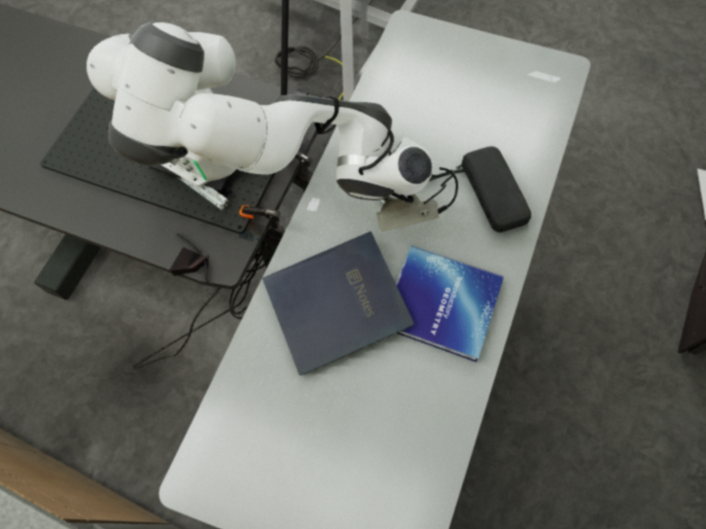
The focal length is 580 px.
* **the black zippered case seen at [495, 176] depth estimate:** 1.5m
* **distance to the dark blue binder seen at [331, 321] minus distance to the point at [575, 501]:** -0.5m
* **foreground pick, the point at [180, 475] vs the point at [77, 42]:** the point at [180, 475]
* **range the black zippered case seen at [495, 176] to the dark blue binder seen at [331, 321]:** 0.6m
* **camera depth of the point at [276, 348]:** 1.3m
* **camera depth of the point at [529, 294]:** 2.2m
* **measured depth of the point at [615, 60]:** 2.6m
